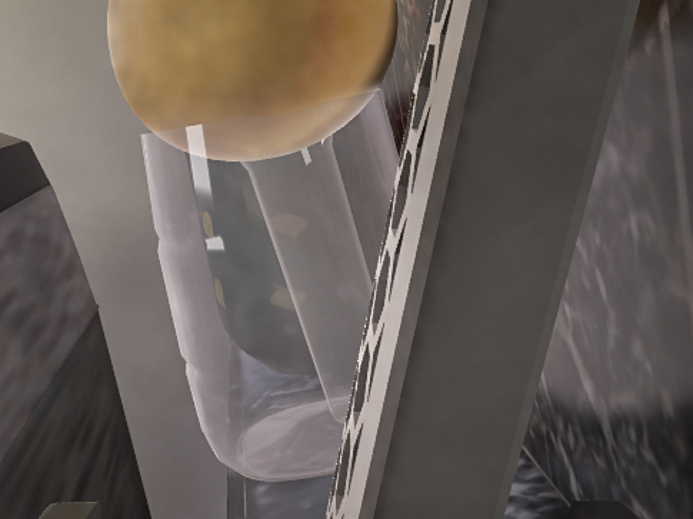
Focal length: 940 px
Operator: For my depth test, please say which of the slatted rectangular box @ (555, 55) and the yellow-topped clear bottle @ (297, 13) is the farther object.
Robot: the yellow-topped clear bottle
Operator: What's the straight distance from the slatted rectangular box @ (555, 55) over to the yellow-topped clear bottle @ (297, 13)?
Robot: 259 millimetres
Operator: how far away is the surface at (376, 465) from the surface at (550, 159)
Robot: 44 millimetres
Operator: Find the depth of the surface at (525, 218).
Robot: 113 millimetres
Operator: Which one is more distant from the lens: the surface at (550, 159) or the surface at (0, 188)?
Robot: the surface at (0, 188)
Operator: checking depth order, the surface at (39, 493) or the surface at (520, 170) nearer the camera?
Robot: the surface at (520, 170)
